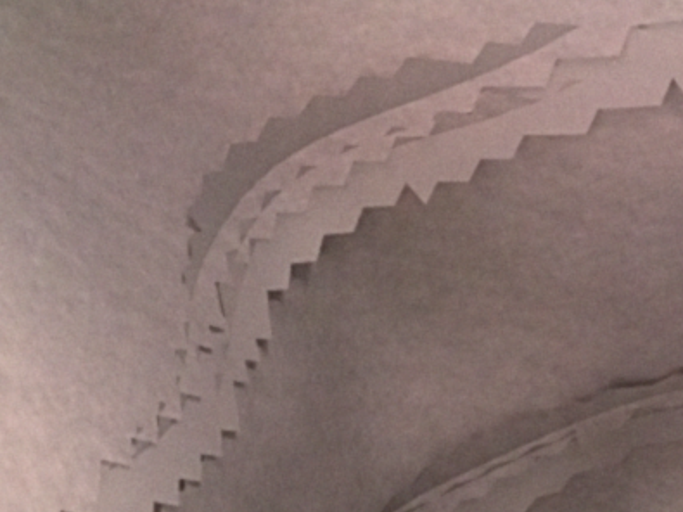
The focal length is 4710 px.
point (x=291, y=376) depth from viewpoint = 51.2 centimeters
point (x=322, y=249) range from camera = 51.5 centimeters
depth of point (x=54, y=82) = 48.3 centimeters
point (x=656, y=142) / point (x=291, y=376) distance = 4.7 centimeters
point (x=486, y=268) distance to camera = 52.5 centimeters
depth to point (x=543, y=66) = 50.1 centimeters
point (x=324, y=25) camera range = 50.1 centimeters
